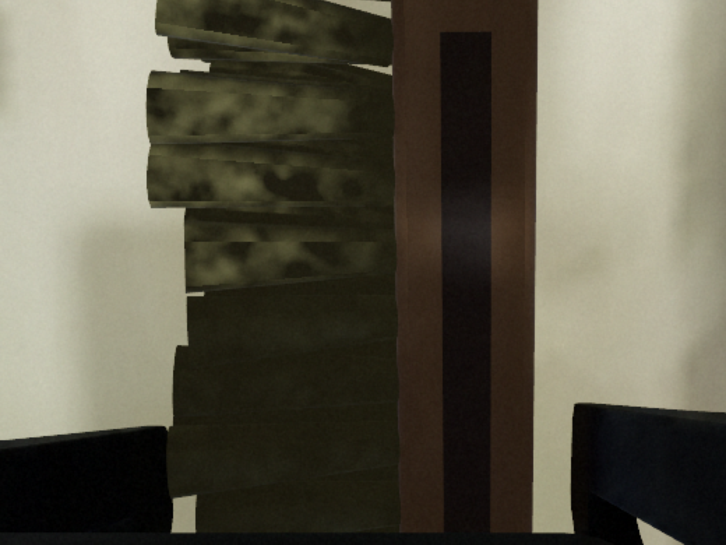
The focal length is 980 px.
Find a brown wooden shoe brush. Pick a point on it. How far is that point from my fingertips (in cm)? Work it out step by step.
Where the fingertips would meet: at (371, 463), depth ≈ 12.9 cm
Brown wooden shoe brush: at (409, 298), depth ≈ 10.1 cm
Forward = object depth - fingertip depth = 10.1 - 12.9 = -2.8 cm
Right of the fingertips ≈ 0.6 cm
Down from the fingertips ≈ -2.4 cm
Straight-line distance = √(forward² + right² + down²) = √((-2.8)² + 0.6² + (-2.4)²) = 3.7 cm
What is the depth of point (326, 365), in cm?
10.4
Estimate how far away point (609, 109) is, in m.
0.14
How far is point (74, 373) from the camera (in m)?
0.14
